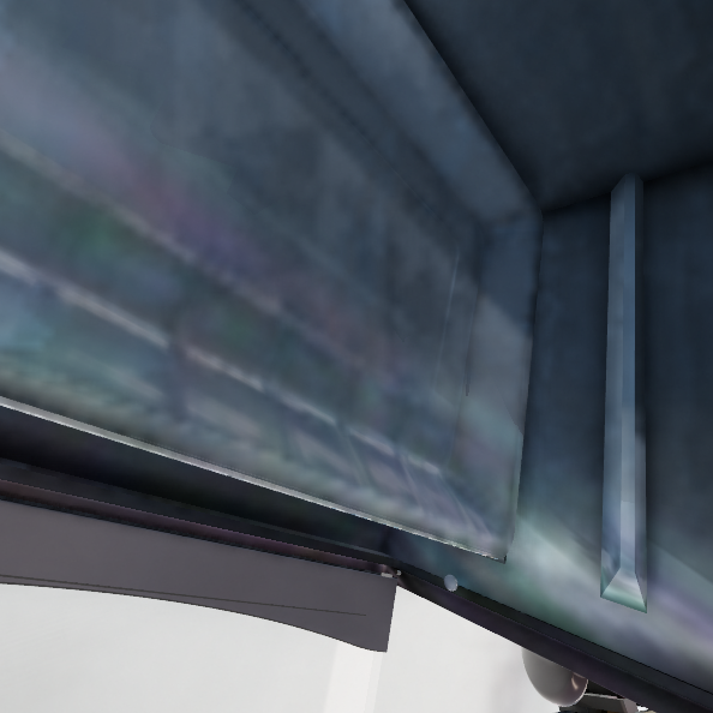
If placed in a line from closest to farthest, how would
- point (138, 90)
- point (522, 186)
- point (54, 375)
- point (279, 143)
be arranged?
point (54, 375) < point (138, 90) < point (279, 143) < point (522, 186)

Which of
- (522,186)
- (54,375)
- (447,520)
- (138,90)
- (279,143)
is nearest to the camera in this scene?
(54,375)

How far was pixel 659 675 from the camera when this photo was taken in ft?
0.390

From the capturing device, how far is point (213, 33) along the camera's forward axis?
8.2 cm

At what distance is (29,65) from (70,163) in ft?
0.056

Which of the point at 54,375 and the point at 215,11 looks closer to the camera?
the point at 54,375

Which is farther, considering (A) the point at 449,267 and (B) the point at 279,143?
(A) the point at 449,267

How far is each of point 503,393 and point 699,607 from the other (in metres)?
0.071

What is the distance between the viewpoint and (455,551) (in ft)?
0.523

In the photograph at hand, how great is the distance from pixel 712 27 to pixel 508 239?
78 mm

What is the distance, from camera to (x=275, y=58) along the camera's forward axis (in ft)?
0.314

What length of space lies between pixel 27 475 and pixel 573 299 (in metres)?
0.190

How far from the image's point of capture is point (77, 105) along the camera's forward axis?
2.35 inches

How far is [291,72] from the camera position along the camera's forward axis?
99 mm

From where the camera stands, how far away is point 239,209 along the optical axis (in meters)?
0.085

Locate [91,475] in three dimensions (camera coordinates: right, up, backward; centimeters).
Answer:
(-7.1, -3.1, -9.2)

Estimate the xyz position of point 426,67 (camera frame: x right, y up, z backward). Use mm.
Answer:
(20, 96, -130)

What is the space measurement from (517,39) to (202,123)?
11.0cm

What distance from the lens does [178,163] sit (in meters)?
0.074

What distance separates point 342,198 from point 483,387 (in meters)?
0.089

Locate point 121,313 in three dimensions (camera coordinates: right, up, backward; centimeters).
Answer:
(-4.6, 0.9, -6.6)

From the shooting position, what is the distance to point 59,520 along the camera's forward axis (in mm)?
81

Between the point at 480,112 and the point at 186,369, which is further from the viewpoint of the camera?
the point at 480,112
